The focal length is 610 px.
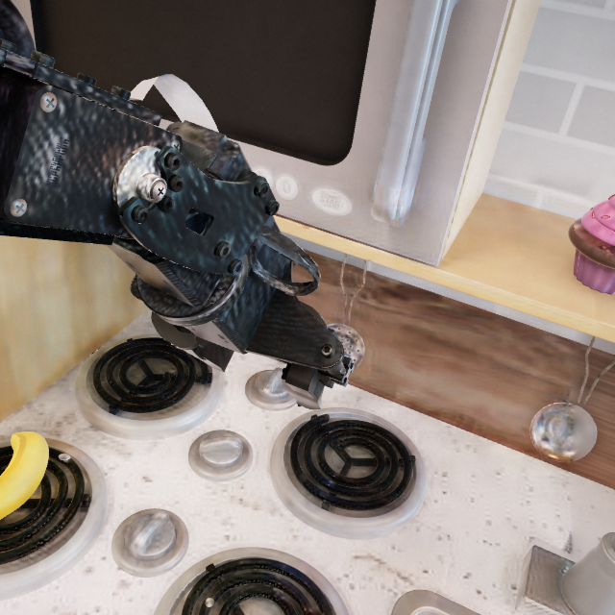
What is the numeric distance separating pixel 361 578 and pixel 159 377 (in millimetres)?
256

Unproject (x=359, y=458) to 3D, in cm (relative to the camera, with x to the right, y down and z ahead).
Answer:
(4.5, 12.9, 51.9)

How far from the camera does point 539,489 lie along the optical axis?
532 millimetres

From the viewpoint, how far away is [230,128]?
0.360m

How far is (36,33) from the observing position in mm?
381

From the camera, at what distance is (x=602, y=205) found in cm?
32.5

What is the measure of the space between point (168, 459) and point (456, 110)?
1.188 ft

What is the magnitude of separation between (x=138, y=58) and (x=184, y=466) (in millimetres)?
314

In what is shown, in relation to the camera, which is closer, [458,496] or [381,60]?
[381,60]

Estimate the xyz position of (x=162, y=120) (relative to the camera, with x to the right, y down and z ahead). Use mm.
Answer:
(-88, -113, 370)

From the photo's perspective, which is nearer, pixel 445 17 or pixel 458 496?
pixel 445 17

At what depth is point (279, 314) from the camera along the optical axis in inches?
9.74

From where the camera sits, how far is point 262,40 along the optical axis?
0.326 meters

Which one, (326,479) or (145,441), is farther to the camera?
(145,441)

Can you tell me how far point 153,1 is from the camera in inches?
13.47

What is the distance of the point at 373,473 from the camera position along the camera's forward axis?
50.0 cm

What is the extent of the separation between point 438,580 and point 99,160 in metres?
0.415
